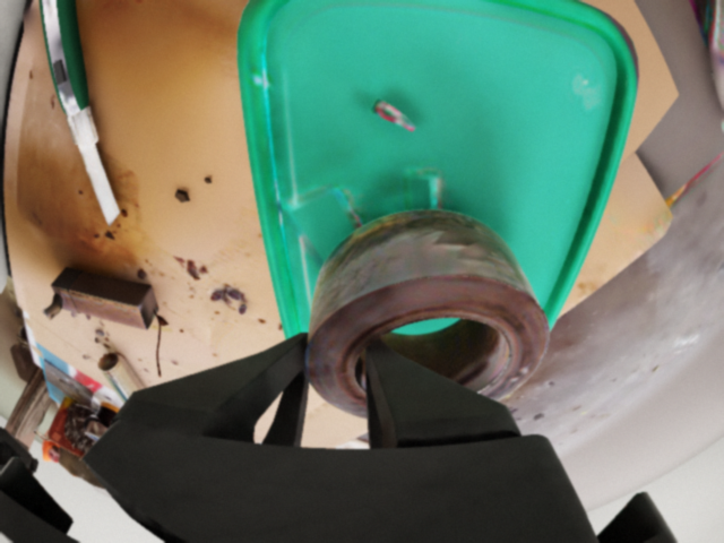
The depth of the flat printed sheet at pixel <41, 352> exceeds that of the green handled knife at pixel <66, 75> by 22 centimetres.
The depth of the point at <519, 223> exceeds that of the tiny red connector at pixel <394, 117> by 3 centimetres.
The depth of the point at <125, 14> exceeds that of the thick grayish-brown ring at pixel <449, 258> by 3 centimetres.
The depth of the point at <93, 429> exceeds that of the point at <431, 68> by 27 centimetres.
